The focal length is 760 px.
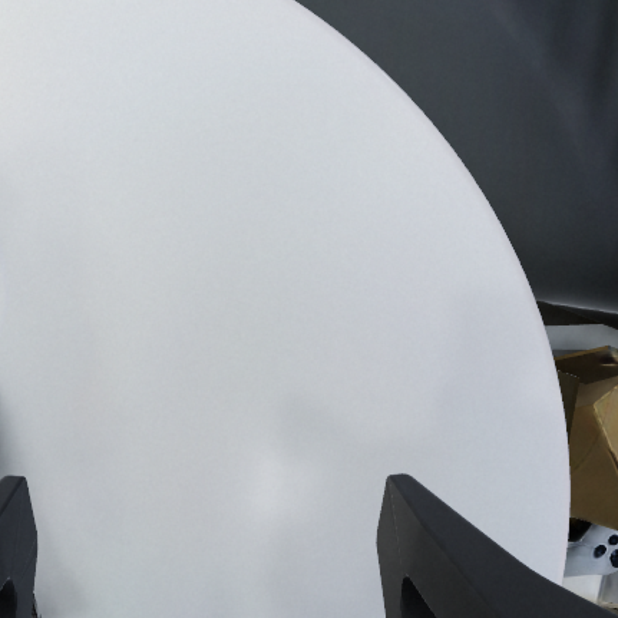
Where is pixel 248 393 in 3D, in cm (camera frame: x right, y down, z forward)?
(-2.1, 3.0, 26.8)

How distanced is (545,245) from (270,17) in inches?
9.38

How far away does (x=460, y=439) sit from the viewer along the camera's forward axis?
11.33 inches

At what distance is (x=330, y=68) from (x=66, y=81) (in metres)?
0.099

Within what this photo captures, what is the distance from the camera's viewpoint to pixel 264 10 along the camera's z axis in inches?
10.68

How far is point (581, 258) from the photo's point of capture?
44.3 centimetres

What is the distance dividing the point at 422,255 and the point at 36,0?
17.4cm

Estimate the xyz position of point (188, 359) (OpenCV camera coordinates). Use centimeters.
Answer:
(-4.1, 1.8, 26.2)

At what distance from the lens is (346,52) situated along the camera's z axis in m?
0.279

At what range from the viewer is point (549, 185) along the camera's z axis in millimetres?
419

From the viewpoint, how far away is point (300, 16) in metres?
0.275

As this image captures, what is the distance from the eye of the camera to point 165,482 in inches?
10.23

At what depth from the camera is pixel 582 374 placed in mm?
593

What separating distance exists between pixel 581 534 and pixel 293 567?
1.411 ft

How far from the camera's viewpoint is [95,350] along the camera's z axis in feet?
0.835

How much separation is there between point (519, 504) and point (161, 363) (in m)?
0.152

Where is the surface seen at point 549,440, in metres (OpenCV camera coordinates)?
(0.097, 0.056, 0.298)
